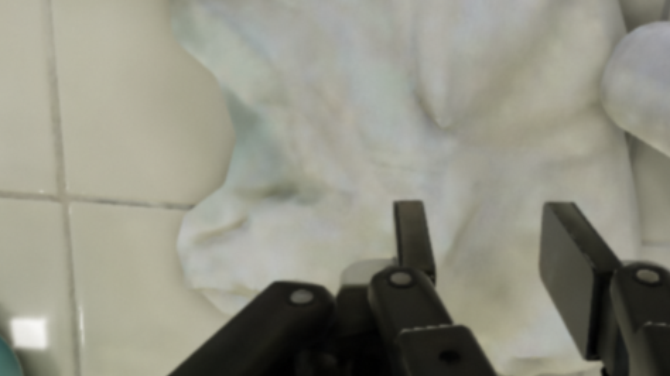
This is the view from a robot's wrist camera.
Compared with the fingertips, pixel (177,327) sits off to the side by four inches left.
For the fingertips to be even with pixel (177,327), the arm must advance four inches.
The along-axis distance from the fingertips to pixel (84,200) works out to four inches.
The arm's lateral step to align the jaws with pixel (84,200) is six inches left.
